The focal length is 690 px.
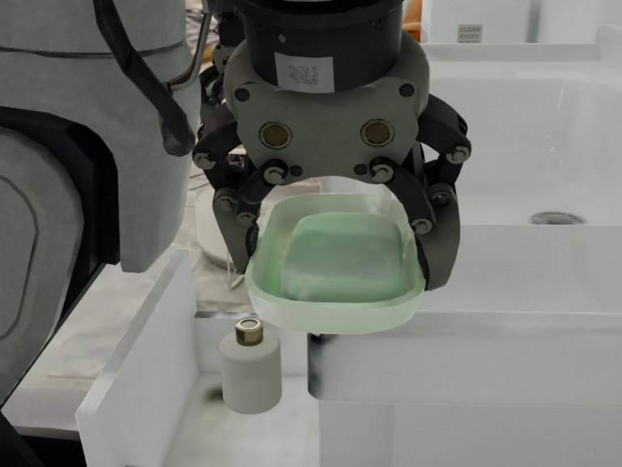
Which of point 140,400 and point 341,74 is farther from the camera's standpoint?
point 140,400

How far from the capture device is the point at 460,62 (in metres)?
1.25

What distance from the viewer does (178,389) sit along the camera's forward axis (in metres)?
0.74

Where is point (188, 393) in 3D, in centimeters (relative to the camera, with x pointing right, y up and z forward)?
(-13.8, -17.9, 77.7)

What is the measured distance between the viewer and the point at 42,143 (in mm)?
527

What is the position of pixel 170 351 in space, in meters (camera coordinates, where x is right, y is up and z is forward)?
(-0.145, -0.121, 0.714)

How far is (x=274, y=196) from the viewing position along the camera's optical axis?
2320 millimetres

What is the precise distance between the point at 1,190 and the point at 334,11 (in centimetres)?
38.0

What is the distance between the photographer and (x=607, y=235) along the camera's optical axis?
0.54 m

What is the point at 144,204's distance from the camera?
22.05 inches

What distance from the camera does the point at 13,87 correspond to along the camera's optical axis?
0.48 m

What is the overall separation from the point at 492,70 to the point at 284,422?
725mm

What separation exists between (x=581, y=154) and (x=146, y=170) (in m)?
0.72

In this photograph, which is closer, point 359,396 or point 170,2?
point 359,396

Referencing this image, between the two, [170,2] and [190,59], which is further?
[190,59]

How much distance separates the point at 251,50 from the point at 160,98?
0.241ft

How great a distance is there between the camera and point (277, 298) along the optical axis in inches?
11.22
